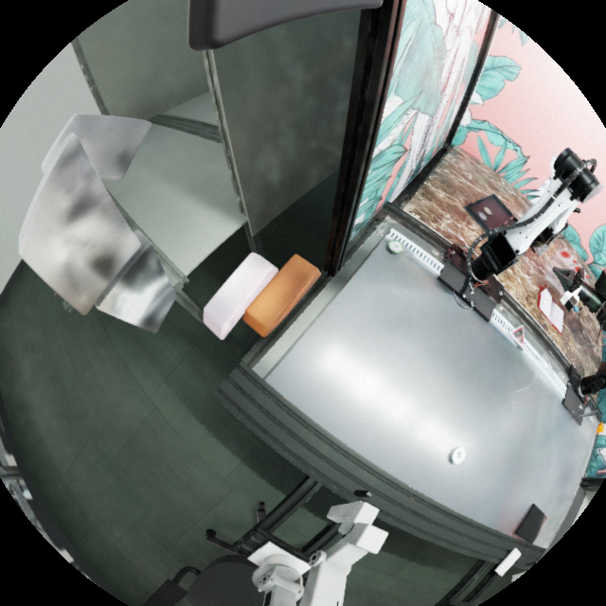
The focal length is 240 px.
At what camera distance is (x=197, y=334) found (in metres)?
1.234

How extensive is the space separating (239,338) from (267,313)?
85.6 cm

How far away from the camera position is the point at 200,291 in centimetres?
133.6

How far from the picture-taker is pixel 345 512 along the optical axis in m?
0.246

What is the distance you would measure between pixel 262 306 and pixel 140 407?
1.196 meters

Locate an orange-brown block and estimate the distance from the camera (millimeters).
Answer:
(295, 271), 460 millimeters

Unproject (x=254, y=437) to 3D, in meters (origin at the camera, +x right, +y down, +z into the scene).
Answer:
(-0.239, 0.661, 1.037)

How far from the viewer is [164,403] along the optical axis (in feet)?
3.535

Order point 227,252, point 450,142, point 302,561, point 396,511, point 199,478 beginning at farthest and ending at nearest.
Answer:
point 227,252 > point 199,478 > point 450,142 > point 396,511 > point 302,561

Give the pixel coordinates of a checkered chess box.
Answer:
(501, 210)

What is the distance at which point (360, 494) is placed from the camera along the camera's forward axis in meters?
0.272

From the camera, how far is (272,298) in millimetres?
446

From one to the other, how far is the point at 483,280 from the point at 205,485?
1.443 meters

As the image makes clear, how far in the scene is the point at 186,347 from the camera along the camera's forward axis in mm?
1205

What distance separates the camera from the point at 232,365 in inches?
46.35

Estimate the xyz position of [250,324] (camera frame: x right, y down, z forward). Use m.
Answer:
(-0.100, 0.040, 0.449)

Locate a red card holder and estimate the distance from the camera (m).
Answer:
[544,305], 0.481 m

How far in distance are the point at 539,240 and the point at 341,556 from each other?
32.94 inches

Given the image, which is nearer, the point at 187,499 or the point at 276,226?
the point at 187,499

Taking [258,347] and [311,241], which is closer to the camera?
[258,347]
